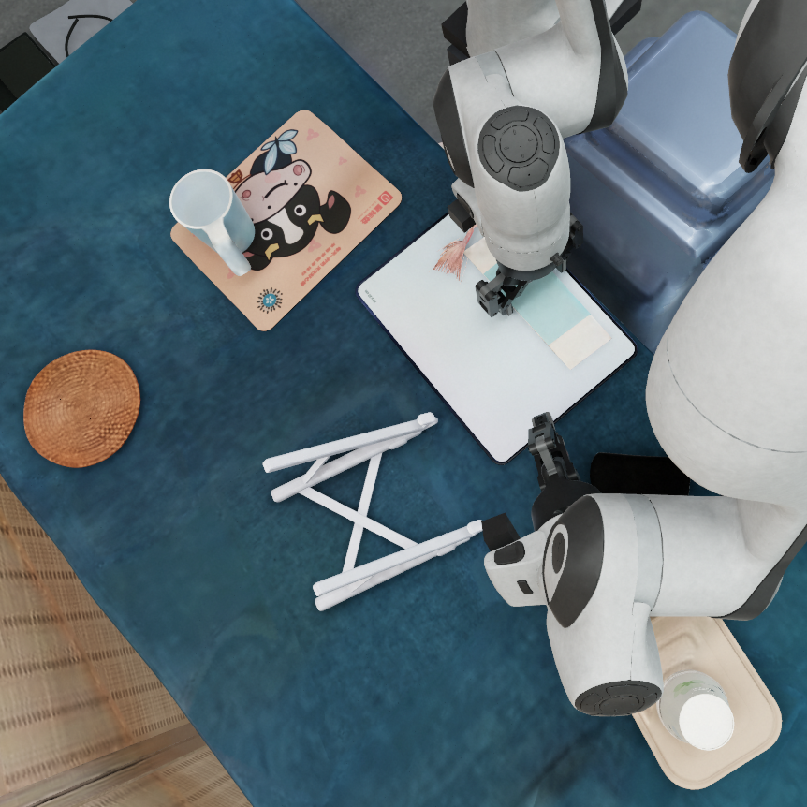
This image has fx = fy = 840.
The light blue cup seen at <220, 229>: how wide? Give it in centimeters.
7.1 cm
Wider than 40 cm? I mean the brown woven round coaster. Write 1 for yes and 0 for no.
0
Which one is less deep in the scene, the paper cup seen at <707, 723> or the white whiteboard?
The paper cup
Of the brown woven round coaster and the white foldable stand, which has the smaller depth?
The white foldable stand
